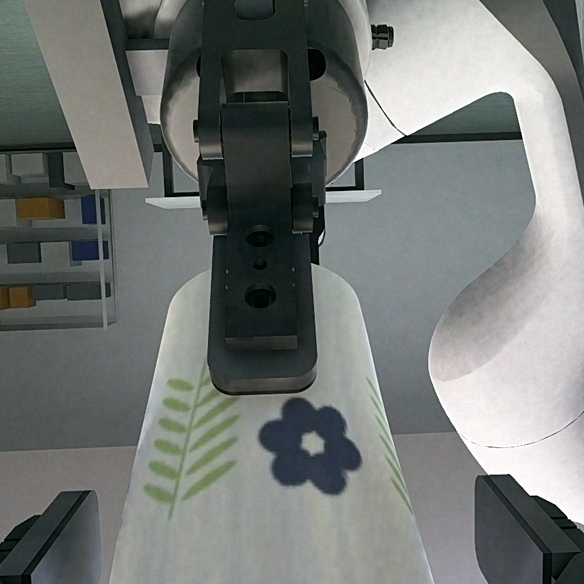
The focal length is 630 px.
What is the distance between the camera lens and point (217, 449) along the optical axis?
0.122 m

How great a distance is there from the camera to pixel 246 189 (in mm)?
139

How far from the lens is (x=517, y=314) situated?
1.280ft

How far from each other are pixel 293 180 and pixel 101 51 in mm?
117

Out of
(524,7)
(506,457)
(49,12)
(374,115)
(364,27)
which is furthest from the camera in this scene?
(506,457)

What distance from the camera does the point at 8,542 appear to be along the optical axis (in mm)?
123

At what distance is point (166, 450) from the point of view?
5.07 inches

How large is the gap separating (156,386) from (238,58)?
0.079 metres

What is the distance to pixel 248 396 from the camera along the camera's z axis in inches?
5.08

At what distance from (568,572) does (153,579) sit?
0.069 m

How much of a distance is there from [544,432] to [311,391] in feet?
1.088

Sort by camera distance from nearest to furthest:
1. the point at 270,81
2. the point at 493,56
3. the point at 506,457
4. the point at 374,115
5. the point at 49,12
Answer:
1. the point at 270,81
2. the point at 49,12
3. the point at 493,56
4. the point at 374,115
5. the point at 506,457

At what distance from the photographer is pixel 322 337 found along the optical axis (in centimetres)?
14.3

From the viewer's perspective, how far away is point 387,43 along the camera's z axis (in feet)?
0.857

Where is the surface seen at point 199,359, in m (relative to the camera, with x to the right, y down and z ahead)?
(-0.021, 0.015, 0.140)

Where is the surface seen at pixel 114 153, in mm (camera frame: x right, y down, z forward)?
(-73, -57, 260)

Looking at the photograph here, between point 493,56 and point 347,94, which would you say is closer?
point 347,94

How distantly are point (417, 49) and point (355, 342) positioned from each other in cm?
21.8

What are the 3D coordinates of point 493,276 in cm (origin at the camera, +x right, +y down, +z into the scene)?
(13.5, -1.0, 42.2)

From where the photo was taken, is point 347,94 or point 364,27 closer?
point 347,94

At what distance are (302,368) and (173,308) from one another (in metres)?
0.053

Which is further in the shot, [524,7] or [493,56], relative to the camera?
[493,56]

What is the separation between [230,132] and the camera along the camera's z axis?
13.3 cm
